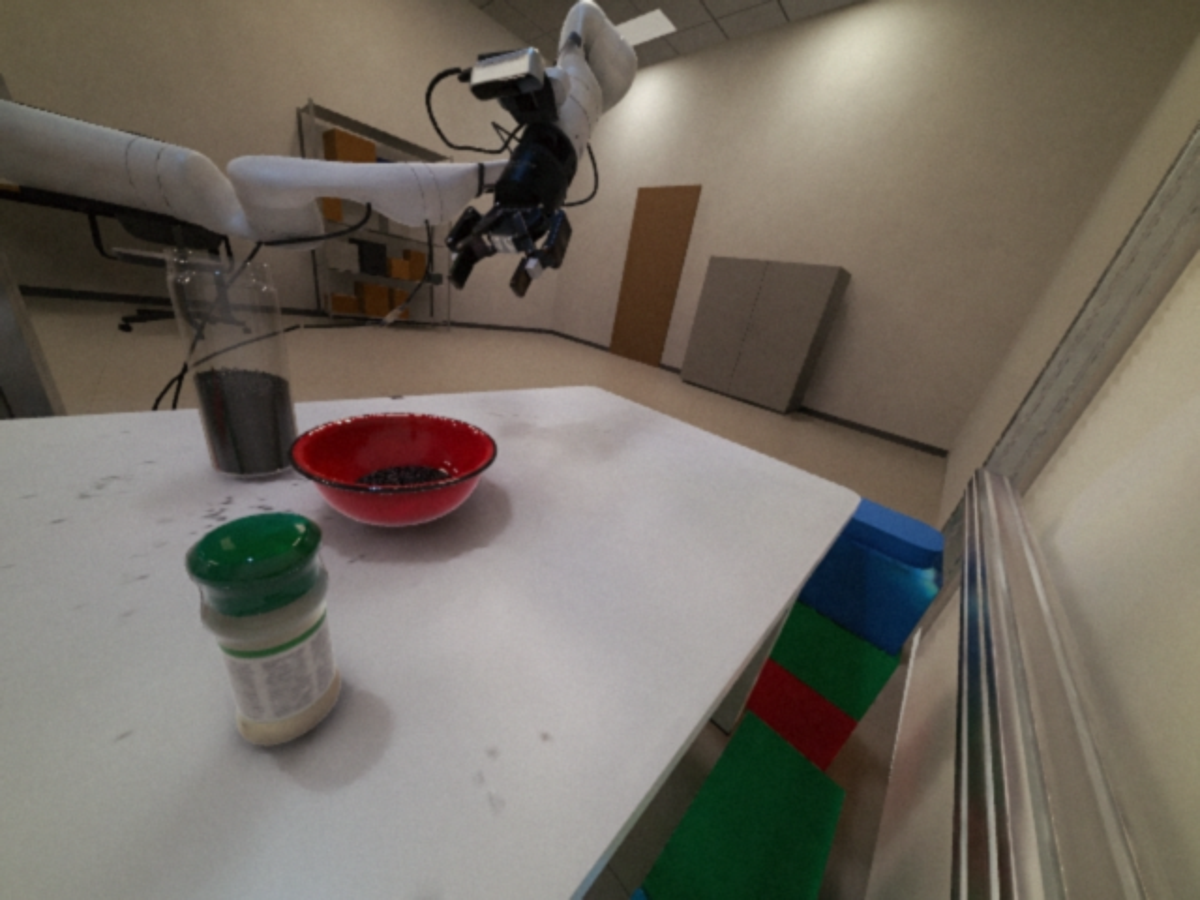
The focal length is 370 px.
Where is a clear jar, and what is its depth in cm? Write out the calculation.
Position in the image: (254, 374)
Endpoints: (214, 255), (267, 473)
Size in the image = √((267 − 214)² + (473 − 255)²) = 224 px
Real size ≈ 18.0 cm
Depth = focal length × real size / size in the image = 370 × 18.0 / 224 = 29.7 cm
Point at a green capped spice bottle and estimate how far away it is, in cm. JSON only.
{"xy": [267, 702], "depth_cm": 15.5}
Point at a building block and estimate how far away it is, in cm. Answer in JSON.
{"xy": [769, 835], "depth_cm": 48.3}
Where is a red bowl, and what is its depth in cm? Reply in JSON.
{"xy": [398, 437], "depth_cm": 38.3}
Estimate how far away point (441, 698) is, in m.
0.20
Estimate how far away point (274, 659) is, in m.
0.15
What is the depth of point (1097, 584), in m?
0.42
